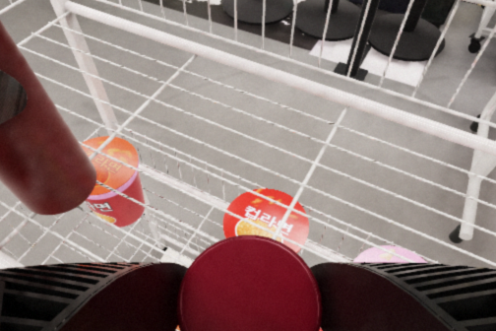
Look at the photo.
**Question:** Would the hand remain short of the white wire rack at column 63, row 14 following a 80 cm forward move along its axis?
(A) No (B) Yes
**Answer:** (A)

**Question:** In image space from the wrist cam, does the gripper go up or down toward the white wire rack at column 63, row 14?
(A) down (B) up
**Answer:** (B)

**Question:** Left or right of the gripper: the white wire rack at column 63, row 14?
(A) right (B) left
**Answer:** (B)

